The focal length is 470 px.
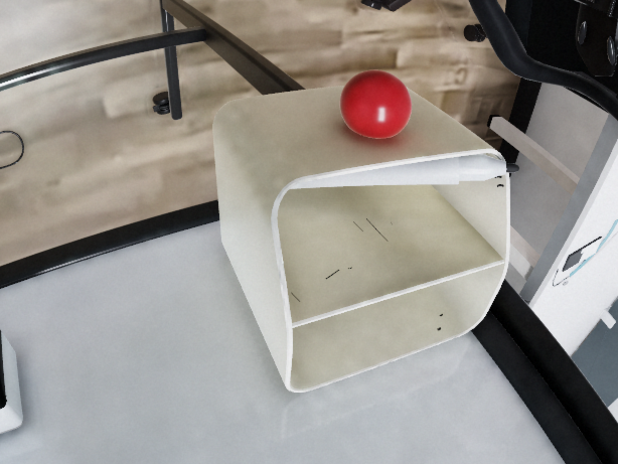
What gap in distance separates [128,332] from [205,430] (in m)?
0.074

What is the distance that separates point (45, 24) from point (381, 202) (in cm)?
94.0

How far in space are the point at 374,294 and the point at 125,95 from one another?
3.342 feet

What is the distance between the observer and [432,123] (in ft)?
0.698

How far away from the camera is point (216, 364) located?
0.729 ft

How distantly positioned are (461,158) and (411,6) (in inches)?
48.24

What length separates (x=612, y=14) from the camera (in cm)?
59.3

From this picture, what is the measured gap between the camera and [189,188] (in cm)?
129.1

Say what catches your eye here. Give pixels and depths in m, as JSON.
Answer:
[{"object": "cream holder box", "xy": [337, 311], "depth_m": 0.186}, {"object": "chair", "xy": [569, 0], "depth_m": 0.742}]

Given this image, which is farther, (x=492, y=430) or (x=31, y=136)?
(x=31, y=136)

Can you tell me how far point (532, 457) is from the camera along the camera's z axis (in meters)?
0.194

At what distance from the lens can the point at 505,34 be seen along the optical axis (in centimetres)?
83.8

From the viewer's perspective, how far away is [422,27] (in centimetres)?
129.3

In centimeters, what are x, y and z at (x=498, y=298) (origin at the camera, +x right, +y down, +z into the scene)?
(11.2, 3.5, 25.9)

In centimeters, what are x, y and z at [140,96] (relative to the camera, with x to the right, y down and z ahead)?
(-39.3, -34.1, 105.2)

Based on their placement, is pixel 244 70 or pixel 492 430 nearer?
pixel 492 430

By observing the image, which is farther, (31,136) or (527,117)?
(527,117)

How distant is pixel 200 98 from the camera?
1.136 metres
